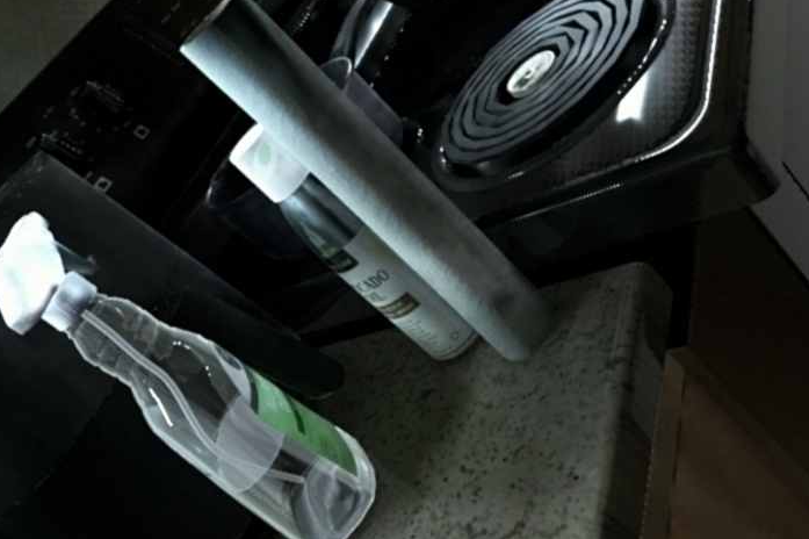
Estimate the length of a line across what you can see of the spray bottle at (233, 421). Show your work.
Real span ≈ 26.7 cm
Opposite edges: (1, 247), (362, 519)
Apparent span = √((362 − 1)² + (519 − 247)²) = 452 px
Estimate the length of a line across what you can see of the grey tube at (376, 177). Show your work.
Real span ≈ 4.2 cm
Opposite edges: (348, 206), (402, 152)
Apparent span = √((402 − 348)² + (206 − 152)²) = 76 px
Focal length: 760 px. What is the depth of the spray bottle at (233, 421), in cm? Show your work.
Depth = focal length × real span / apparent span = 760 × 26.7 / 452 = 44.9 cm
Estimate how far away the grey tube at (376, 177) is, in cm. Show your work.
Depth = focal length × real span / apparent span = 760 × 4.2 / 76 = 42.0 cm
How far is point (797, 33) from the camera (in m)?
0.559
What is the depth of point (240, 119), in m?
0.913
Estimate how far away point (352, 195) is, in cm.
41.2
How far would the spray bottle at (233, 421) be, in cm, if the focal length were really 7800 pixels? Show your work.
Depth = focal length × real span / apparent span = 7800 × 26.7 / 452 = 460.8 cm
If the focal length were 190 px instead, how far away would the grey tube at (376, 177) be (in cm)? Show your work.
Depth = focal length × real span / apparent span = 190 × 4.2 / 76 = 10.5 cm
